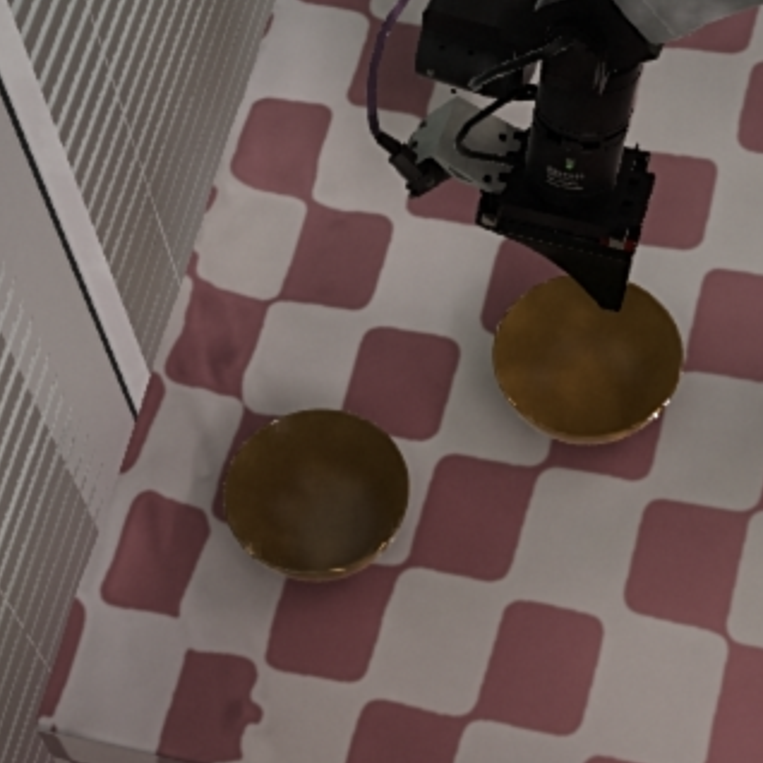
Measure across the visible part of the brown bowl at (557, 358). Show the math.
Actual size ≈ 12.0 cm
Edges: (492, 359), (683, 359)
Size in the image = 683 - 492 = 191 px
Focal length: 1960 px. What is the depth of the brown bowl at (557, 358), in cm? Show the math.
Depth = focal length × actual size / size in the image = 1960 × 12.0 / 191 = 123.1 cm
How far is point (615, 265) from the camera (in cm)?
122.7
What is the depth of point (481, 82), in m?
1.091
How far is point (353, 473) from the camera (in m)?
1.292
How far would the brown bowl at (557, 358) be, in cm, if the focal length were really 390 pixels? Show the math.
Depth = focal length × actual size / size in the image = 390 × 12.0 / 191 = 24.5 cm
